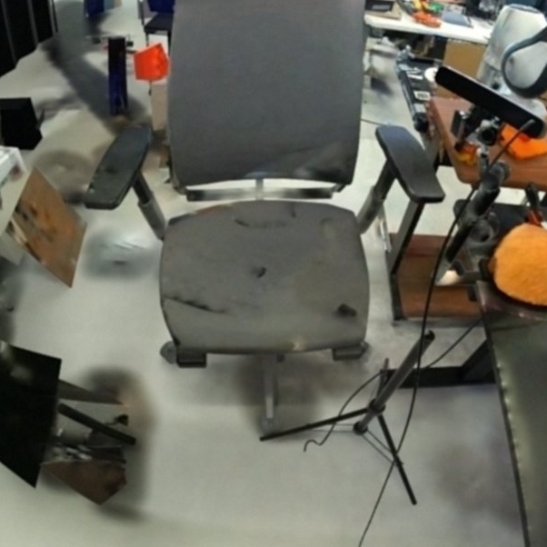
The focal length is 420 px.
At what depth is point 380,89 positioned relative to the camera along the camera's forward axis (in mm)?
2505

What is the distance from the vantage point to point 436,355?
54.18 inches

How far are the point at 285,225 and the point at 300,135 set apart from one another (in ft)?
0.734

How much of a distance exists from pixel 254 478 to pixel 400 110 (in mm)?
2179

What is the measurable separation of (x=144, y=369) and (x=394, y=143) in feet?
3.390

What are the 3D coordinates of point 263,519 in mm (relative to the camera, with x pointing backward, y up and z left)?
(-1060, -697, 53)

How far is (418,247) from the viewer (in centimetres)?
159.0

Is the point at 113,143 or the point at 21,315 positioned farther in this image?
the point at 21,315

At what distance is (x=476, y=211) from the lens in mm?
531

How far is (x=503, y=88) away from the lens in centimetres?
65.4

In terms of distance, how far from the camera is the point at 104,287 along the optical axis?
1.508 metres

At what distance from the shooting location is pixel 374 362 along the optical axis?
1.366 metres

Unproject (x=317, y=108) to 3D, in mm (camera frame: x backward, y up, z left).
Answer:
(-927, 386, -98)

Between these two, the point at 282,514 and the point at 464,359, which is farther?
the point at 464,359

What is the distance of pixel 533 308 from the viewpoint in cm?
62.0

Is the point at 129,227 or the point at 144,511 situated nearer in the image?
the point at 144,511

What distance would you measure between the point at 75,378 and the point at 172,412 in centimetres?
35.4
